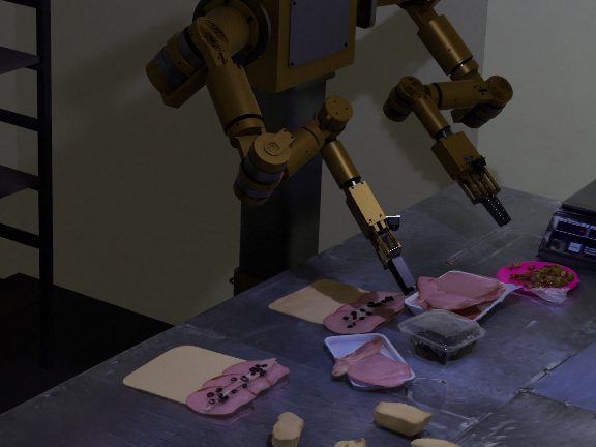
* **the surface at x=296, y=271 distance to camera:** 4.13 meters
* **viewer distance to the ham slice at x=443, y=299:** 3.92 meters
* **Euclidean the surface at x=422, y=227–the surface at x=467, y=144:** 0.24 meters
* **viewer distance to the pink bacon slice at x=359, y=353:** 3.73 meters
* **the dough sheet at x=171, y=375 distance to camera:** 3.61 meters
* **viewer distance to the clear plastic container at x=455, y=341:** 3.68 meters
